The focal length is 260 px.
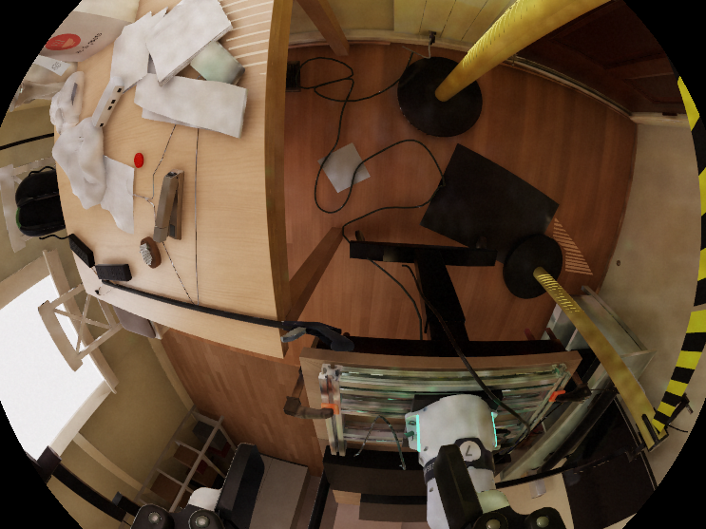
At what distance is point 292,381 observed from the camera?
170.9 cm

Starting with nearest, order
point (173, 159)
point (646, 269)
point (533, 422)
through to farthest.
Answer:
point (173, 159)
point (533, 422)
point (646, 269)

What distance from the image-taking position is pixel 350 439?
1.687 feet

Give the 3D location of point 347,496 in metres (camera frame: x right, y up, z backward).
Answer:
(-0.026, -1.080, -0.874)

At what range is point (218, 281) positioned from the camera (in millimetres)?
464

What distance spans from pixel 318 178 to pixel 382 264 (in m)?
0.492

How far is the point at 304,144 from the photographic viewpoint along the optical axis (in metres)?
1.033

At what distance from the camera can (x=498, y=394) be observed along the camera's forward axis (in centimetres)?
38.7

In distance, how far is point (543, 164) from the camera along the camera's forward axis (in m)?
0.889

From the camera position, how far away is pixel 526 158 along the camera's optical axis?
89.6 centimetres

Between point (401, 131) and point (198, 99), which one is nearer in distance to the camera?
point (198, 99)

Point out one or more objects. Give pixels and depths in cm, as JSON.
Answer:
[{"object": "white napkin", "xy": [133, 68], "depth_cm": 27.7}, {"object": "yellow barrier post", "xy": [532, 272], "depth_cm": 103.8}, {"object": "brown thumb piano", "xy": [146, 249], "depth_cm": 43.1}, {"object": "long paper strip", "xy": [168, 101], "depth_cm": 30.6}, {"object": "mat", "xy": [524, 208], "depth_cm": 99.0}, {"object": "folded white napkins", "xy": [166, 45], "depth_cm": 25.8}]

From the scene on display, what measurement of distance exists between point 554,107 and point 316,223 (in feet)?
4.109

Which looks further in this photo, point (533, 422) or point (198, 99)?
point (533, 422)

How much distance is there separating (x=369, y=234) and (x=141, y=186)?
922 millimetres

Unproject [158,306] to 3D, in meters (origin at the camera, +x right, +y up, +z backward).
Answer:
(-0.506, -0.109, -0.540)

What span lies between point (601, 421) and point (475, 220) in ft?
3.722

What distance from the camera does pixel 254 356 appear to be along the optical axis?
65.39 inches
